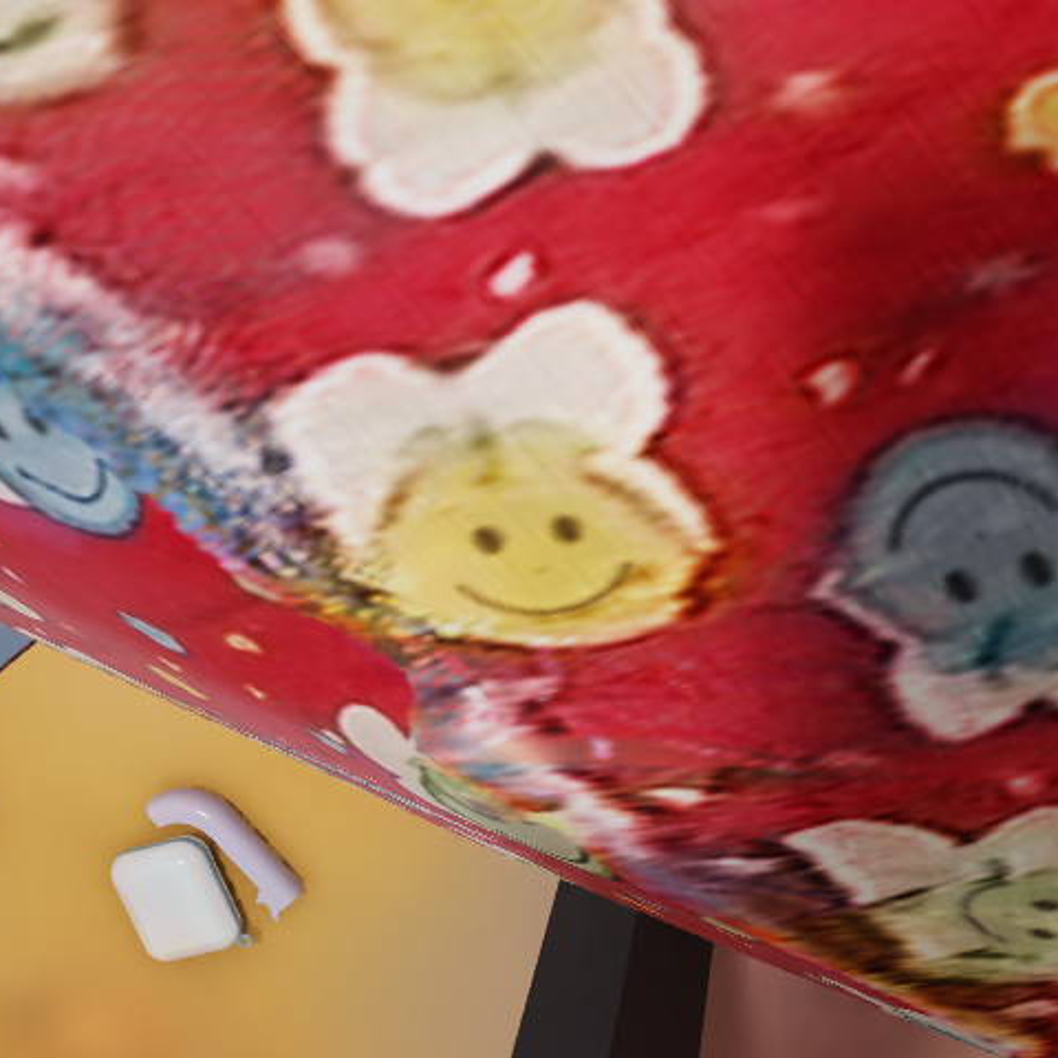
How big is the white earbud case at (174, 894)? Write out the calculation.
Actual span: about 5.4 cm
Edge pixels: (150, 844), (203, 954)
Span in pixels = sqrt((203 - 150)^2 + (954 - 844)^2) = 122 px
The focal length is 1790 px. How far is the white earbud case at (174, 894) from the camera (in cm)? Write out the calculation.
Depth = focal length * actual span / span in pixels = 1790 * 5.4 / 122 = 79.2 cm
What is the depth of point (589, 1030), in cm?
55.2
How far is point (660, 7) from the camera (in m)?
0.149
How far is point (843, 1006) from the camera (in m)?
0.773
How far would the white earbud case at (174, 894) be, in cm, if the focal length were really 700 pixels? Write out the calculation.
Depth = focal length * actual span / span in pixels = 700 * 5.4 / 122 = 31.0 cm
